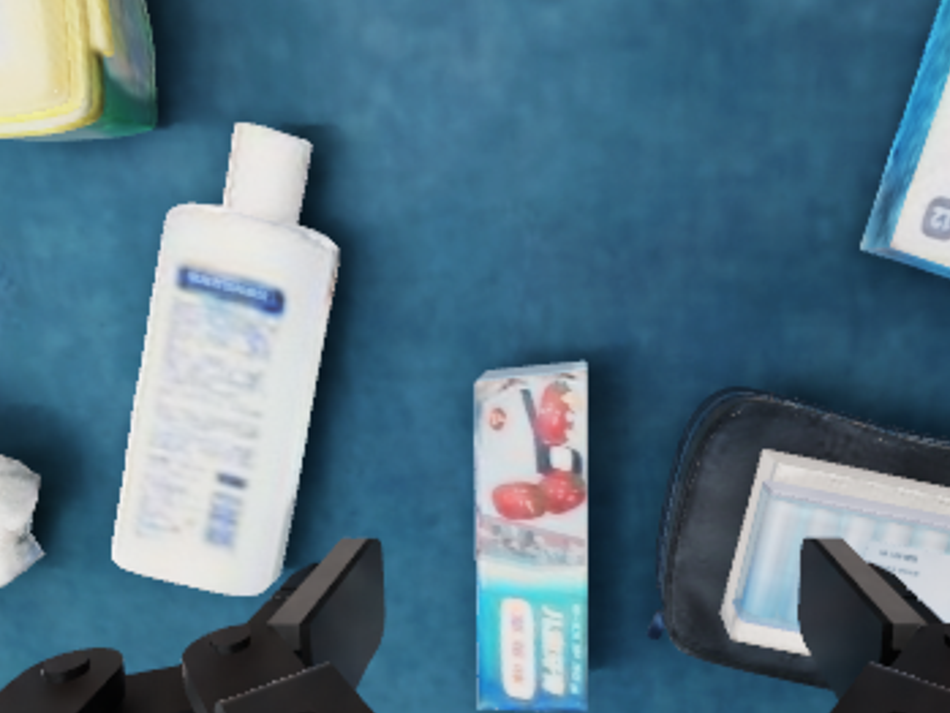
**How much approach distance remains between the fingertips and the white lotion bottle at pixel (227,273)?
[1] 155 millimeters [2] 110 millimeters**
[1] 155 millimeters

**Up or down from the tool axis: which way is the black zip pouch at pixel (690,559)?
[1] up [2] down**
[2] down

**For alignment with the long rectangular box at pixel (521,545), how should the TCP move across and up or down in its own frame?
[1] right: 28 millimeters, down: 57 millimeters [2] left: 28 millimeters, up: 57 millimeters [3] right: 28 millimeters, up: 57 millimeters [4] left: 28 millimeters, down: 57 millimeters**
[4] left: 28 millimeters, down: 57 millimeters

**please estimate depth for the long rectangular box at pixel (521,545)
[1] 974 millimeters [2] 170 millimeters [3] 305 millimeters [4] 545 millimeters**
[3] 305 millimeters

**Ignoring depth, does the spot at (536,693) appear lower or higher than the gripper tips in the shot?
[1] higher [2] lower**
[2] lower

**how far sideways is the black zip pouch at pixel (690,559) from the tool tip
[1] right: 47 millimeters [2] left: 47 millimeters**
[1] right: 47 millimeters

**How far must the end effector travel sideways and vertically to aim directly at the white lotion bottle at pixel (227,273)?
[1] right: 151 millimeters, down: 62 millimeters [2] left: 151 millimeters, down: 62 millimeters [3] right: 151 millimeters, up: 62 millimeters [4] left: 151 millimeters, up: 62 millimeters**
[4] left: 151 millimeters, up: 62 millimeters

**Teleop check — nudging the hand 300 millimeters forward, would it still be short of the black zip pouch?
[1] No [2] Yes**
[1] No

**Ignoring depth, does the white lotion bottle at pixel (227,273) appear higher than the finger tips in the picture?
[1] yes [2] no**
[1] yes

